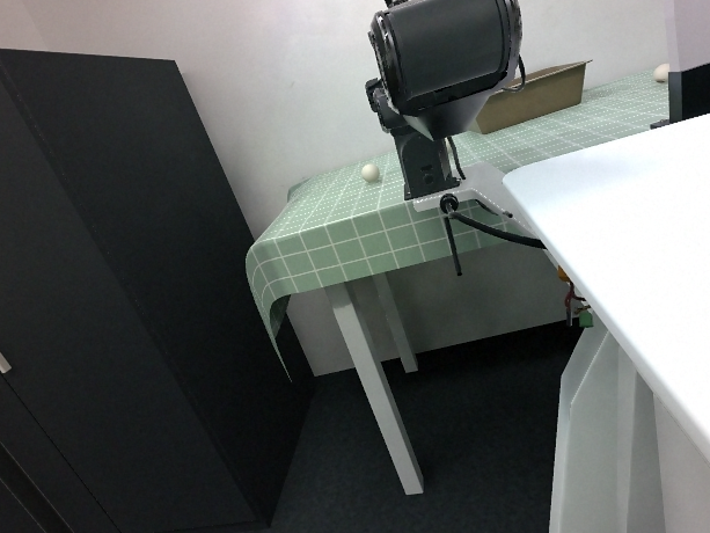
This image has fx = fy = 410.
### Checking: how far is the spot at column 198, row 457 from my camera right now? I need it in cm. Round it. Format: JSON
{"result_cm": 98}

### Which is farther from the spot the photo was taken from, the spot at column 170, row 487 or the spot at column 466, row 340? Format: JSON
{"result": "spot at column 466, row 340"}

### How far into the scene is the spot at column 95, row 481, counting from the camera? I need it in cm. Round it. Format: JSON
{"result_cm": 107}

